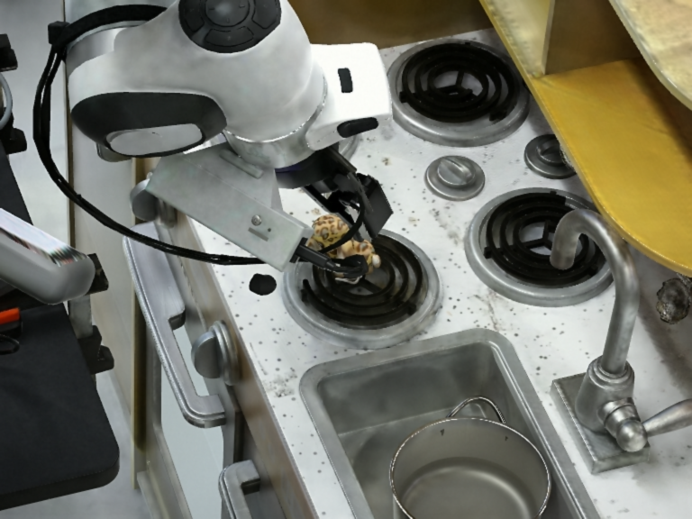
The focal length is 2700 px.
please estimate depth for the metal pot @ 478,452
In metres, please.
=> 2.2 meters
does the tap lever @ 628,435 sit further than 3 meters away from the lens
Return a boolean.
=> False
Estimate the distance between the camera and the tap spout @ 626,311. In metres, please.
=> 2.1 meters
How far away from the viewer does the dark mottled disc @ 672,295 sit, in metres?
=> 2.2 meters
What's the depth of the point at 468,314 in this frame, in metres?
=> 2.3 meters
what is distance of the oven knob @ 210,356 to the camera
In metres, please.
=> 2.3 meters
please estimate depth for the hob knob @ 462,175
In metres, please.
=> 2.4 meters
